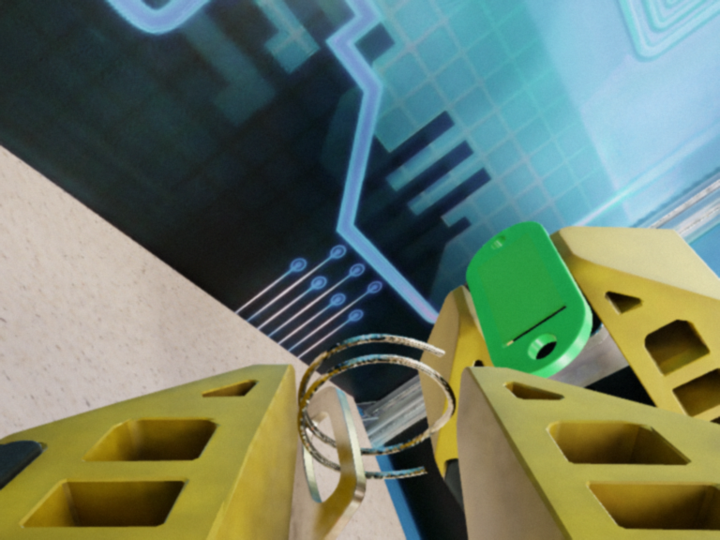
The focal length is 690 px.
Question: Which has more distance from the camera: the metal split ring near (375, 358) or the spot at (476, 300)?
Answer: the spot at (476, 300)

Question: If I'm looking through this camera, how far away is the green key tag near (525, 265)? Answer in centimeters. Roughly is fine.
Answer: ~15 cm

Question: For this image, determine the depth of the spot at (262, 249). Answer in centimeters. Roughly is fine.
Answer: ~68 cm

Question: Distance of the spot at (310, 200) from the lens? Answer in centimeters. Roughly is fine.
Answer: ~66 cm

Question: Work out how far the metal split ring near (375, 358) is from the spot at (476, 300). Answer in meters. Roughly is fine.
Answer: ~0.07 m

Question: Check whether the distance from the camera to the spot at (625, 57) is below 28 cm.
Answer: no

